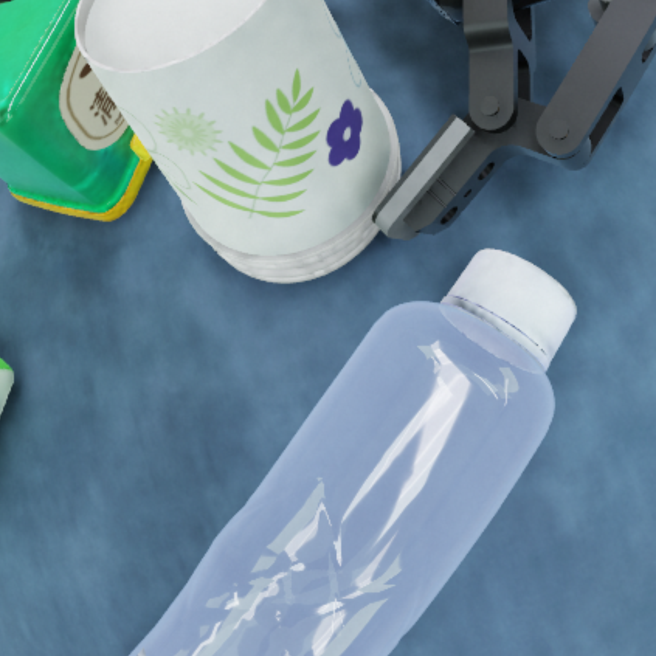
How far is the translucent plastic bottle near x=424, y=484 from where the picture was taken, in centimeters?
12.0

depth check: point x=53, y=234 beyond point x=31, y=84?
yes

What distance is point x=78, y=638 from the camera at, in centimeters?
18.3

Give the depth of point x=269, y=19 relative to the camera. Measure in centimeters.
10.2

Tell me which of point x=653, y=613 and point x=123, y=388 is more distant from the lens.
point x=123, y=388

